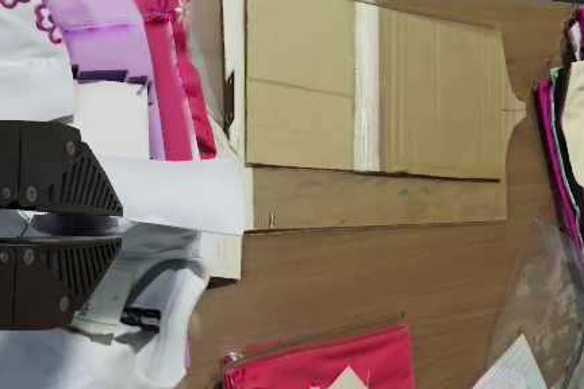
Getting the fingertips onto the tan cardboard sheet at (407, 116) requires moving 22.0 cm to the right, 13.2 cm up and 36.0 cm forward.
The distance separating the brown cardboard sheet at (383, 204) from the fingertips is 39.3 cm.
